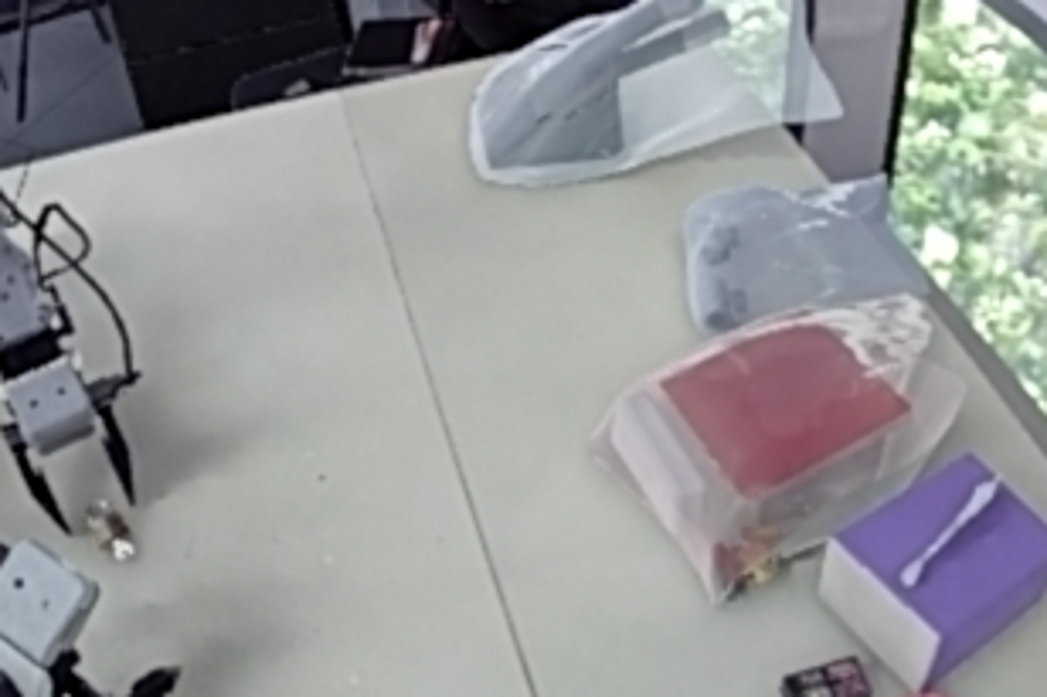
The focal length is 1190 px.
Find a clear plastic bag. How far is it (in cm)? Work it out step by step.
Location: (817, 389)
Opposite edges: (646, 509), (924, 345)
Apparent size = sqrt((924 - 646)^2 + (509 - 345)^2) = 323 px
True size: about 21.8 cm
Depth = focal length * true size / apparent size = 1190 * 21.8 / 323 = 80.3 cm
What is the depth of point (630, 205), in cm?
104.3
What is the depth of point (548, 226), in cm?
103.2
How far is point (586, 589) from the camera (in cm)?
74.9
